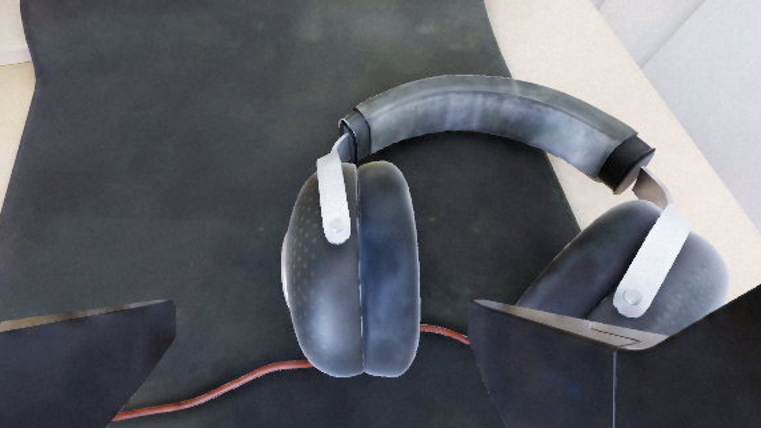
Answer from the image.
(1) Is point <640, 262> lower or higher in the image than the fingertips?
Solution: Higher.
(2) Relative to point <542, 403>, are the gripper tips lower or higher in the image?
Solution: Higher.
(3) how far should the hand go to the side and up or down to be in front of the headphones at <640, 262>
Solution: 11.5 centimetres to the right and 0.9 centimetres up.
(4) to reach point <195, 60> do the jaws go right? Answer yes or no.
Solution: No.
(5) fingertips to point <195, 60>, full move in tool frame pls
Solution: 14.1 centimetres to the left, 15.0 centimetres up and 21.5 centimetres forward.
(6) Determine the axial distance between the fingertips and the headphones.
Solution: Around 3.7 centimetres.
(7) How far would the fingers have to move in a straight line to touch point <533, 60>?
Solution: Around 31.1 centimetres.
